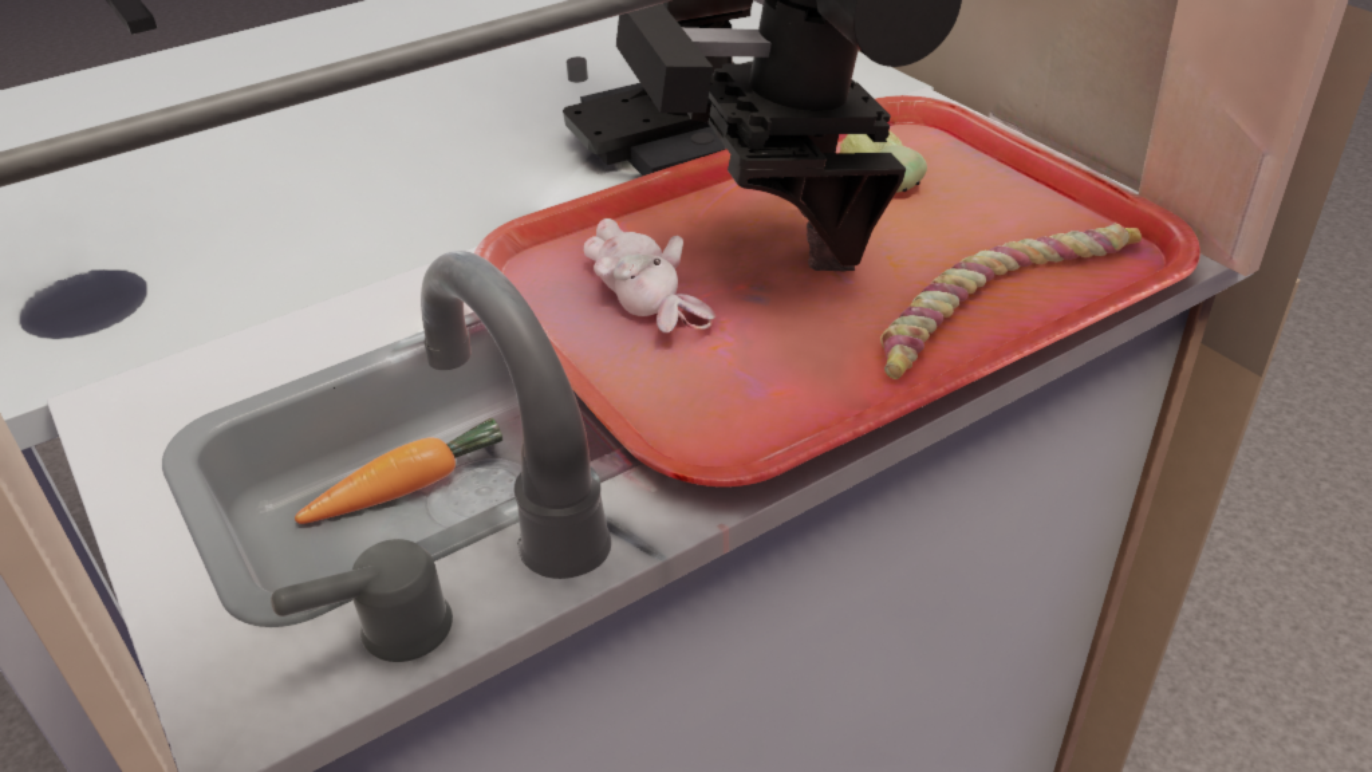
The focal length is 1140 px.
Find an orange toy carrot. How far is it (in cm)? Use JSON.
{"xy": [429, 463], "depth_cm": 66.7}
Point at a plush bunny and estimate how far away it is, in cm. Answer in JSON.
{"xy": [637, 286], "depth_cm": 68.2}
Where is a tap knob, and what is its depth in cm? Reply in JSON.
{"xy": [398, 586], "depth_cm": 49.0}
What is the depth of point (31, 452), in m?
1.155
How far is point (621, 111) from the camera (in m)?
0.881
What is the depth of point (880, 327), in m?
0.683
